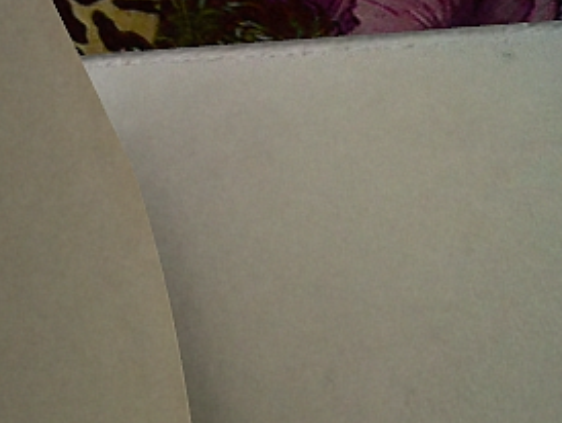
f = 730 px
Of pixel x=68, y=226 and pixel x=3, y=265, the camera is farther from pixel x=68, y=226.
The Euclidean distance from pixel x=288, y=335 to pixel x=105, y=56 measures 4.7 in.
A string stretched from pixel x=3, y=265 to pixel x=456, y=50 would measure 6.8 in.
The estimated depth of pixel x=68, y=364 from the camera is 3.2 in.
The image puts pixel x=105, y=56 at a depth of 9.5 in.
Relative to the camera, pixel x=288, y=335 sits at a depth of 6.7 in.
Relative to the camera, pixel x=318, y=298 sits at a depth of 6.9 in.
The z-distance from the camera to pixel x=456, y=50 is 8.5 in.
